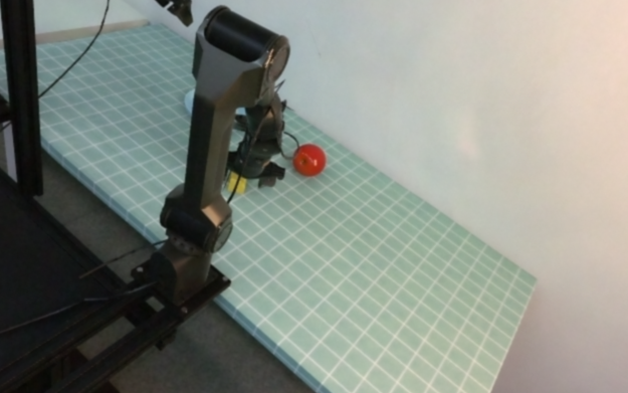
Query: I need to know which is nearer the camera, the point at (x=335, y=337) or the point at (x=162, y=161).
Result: the point at (x=335, y=337)
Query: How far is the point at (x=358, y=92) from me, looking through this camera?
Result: approx. 121.2 cm
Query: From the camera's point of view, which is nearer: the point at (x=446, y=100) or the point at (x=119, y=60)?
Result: the point at (x=446, y=100)
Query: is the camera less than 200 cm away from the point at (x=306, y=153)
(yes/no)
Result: yes
